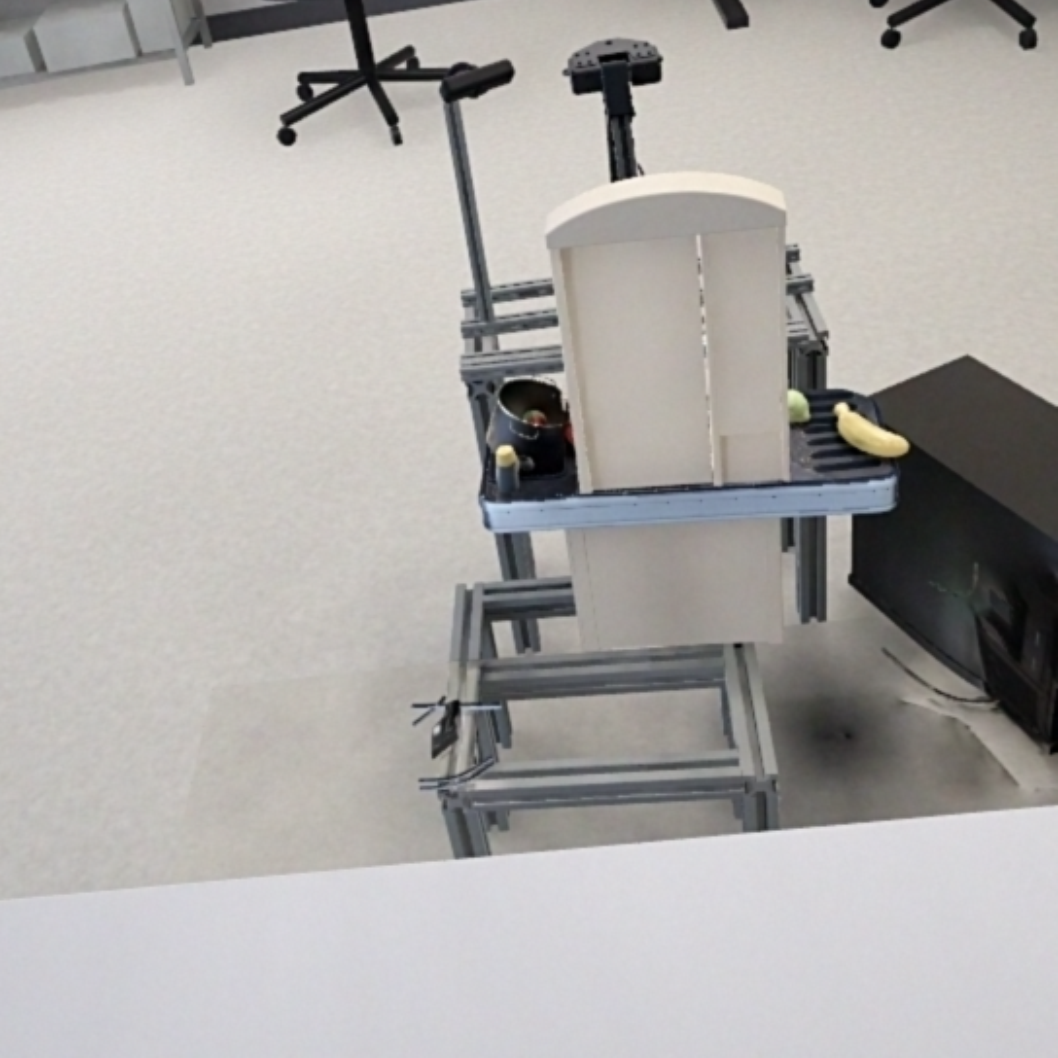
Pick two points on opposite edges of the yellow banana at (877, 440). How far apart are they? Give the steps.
Real size ≈ 8.0 cm
Edges: (838, 417), (900, 455)
Apparent size = √((900 − 838)² + (455 − 417)²) = 73 px
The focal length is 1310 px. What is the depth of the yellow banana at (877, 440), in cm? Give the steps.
Depth = focal length × real size / apparent size = 1310 × 8.0 / 73 = 143.6 cm
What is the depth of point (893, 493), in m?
1.420
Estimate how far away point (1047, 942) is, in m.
0.695
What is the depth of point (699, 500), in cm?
144.9
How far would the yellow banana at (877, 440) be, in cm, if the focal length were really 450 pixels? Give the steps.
Depth = focal length × real size / apparent size = 450 × 8.0 / 73 = 49.3 cm
